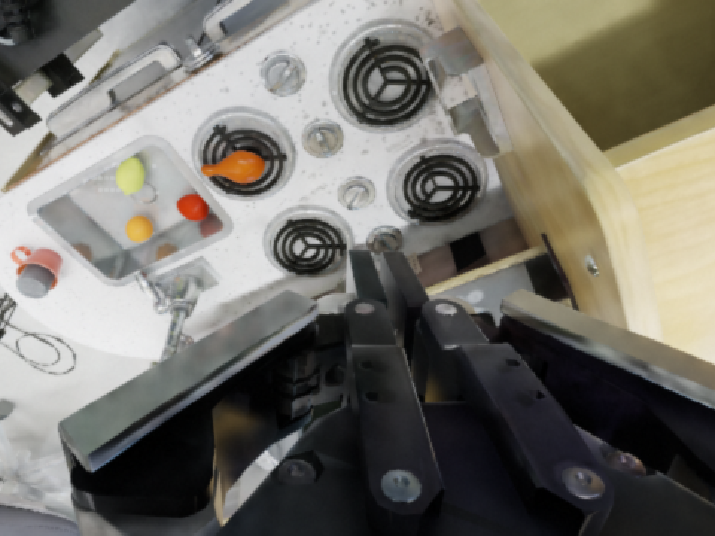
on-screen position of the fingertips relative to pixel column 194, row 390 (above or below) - Above.
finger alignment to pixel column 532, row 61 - Right: 169 mm and up: 42 mm.
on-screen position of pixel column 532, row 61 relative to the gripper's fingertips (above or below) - Above.
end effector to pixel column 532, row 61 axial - 289 mm.
